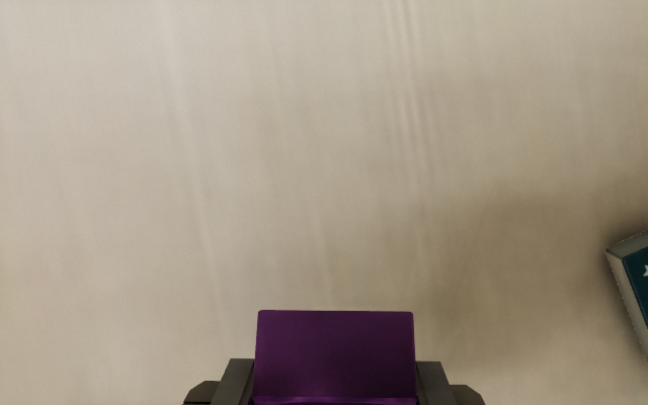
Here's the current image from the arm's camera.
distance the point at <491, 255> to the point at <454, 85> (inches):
2.7
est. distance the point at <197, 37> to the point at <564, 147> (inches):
5.7
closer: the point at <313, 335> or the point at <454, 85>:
point at <313, 335>
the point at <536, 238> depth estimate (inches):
11.3
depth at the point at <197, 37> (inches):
10.6
